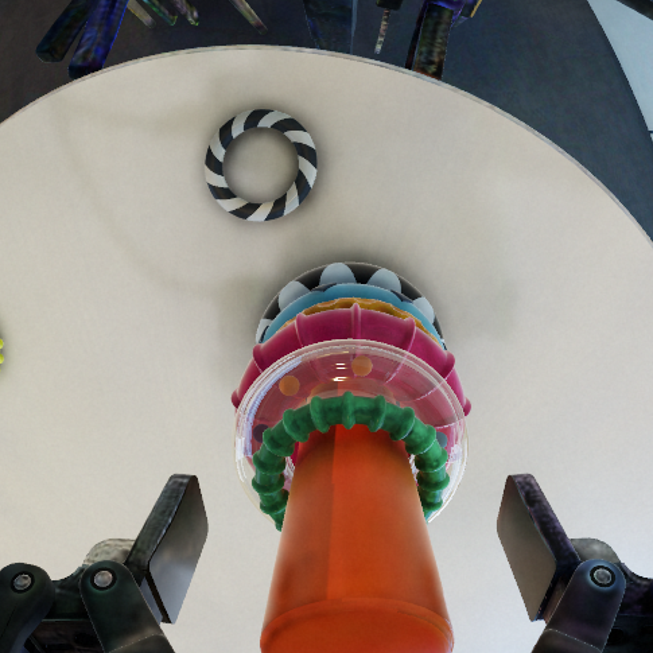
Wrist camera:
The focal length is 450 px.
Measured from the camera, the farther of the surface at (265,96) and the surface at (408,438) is the surface at (265,96).
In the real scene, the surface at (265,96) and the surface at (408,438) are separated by 7.5 inches, point to point.
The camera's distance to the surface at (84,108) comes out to 8.7 inches.
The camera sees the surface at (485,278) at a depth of 9.4 inches.
